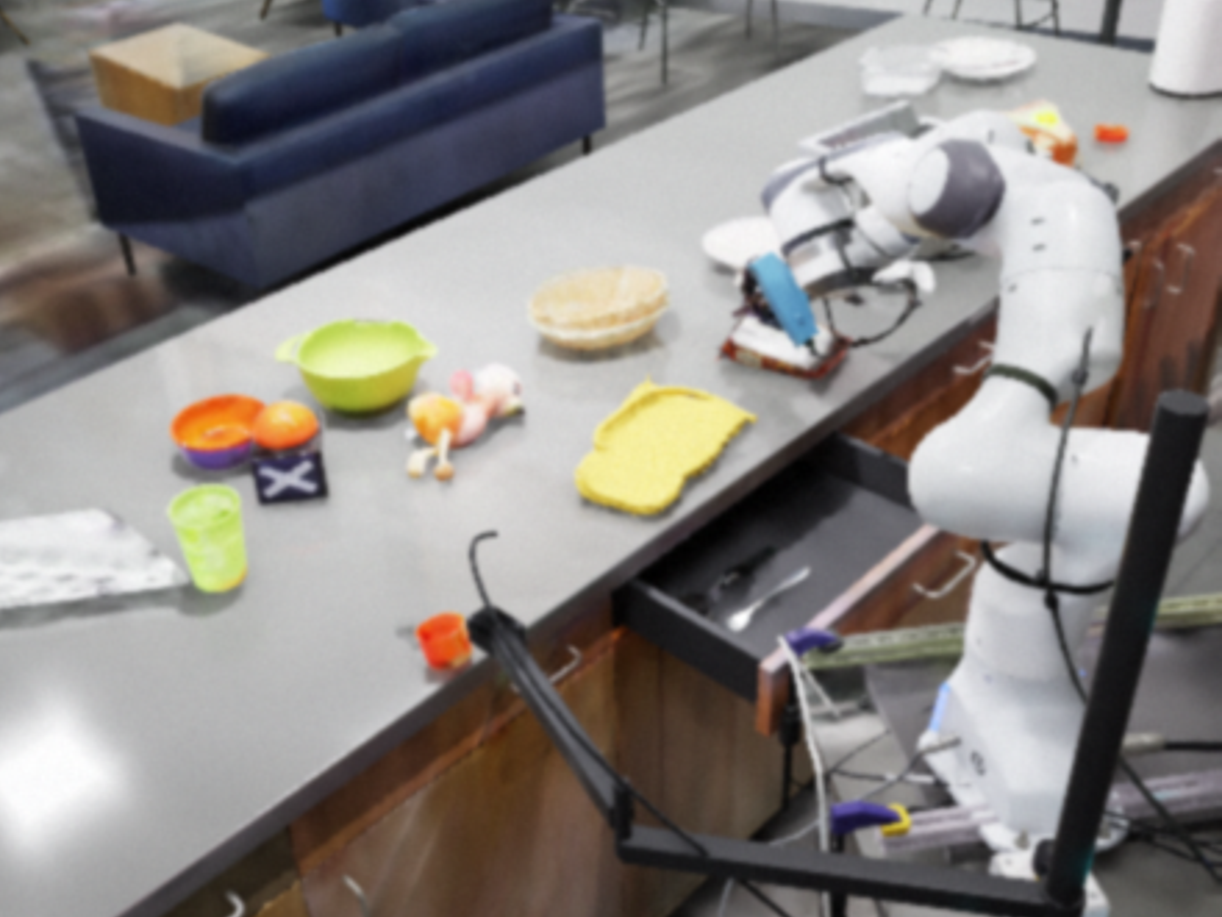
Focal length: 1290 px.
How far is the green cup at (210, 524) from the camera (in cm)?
161.6
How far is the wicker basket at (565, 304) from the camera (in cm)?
202.8
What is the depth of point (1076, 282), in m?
1.19
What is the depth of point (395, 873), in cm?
154.5
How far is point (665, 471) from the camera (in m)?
1.72
